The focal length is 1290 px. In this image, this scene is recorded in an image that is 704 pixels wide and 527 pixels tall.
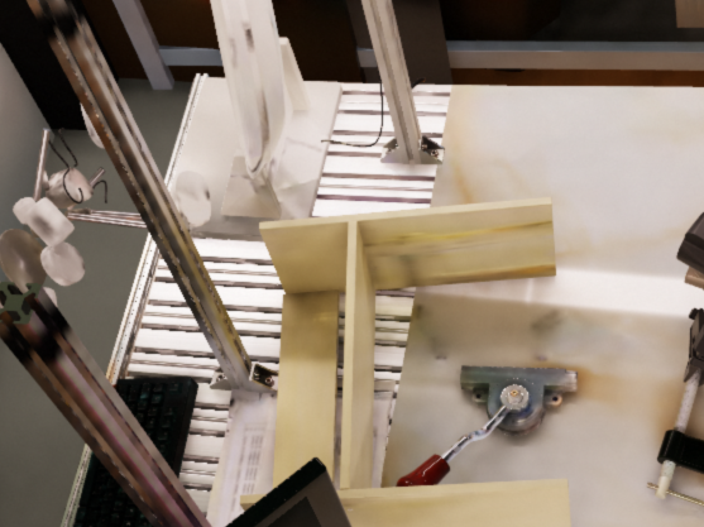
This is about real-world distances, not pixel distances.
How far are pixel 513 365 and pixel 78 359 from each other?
92.9 centimetres

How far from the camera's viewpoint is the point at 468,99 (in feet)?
6.480

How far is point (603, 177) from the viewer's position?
1.852 meters

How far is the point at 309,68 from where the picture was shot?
298.1 centimetres

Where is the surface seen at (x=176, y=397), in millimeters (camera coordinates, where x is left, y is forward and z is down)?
(240, 1747, 183)

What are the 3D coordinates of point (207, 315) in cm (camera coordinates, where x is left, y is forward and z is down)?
(17.8, 159.1, 6.4)

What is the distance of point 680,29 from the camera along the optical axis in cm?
281.8

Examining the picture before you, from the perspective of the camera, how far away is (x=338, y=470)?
5.469ft

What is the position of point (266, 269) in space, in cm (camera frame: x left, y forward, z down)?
(12.4, 186.8, 1.0)

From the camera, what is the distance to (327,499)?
1.158m

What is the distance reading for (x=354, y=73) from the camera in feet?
9.710

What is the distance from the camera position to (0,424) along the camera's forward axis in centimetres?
267.8

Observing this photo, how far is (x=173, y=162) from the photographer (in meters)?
1.998
